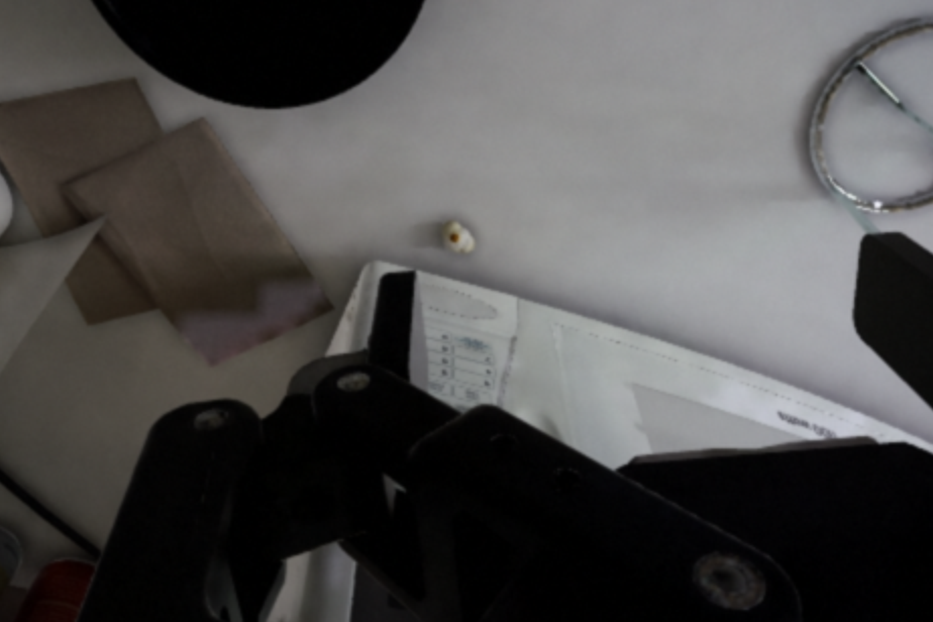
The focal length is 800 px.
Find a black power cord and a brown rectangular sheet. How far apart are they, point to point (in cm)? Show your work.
Black power cord: at (69, 530), depth ≈ 66.4 cm
Brown rectangular sheet: at (162, 192), depth ≈ 51.6 cm
Offset across the image ≈ 30.5 cm
Depth offset = 66.4 − 51.6 = 14.8 cm
Straight-line distance = √(offset across the image² + depth offset²) = √(30.5² + 14.8²) = 33.9 cm
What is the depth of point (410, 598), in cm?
10.4
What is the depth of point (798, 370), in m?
0.609
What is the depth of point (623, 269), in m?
0.560
